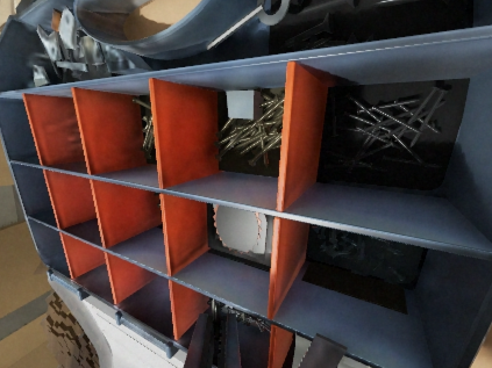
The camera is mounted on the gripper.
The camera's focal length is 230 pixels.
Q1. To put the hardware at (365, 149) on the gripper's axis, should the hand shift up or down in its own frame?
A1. Up.

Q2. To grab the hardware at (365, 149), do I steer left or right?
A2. Right.

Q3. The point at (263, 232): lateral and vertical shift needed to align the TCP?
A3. 2.4 centimeters to the right, 5.1 centimeters up.

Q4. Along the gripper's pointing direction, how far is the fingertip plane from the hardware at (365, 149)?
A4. ~1.3 centimeters.

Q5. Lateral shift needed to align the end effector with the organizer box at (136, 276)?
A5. 6.6 centimeters to the left.

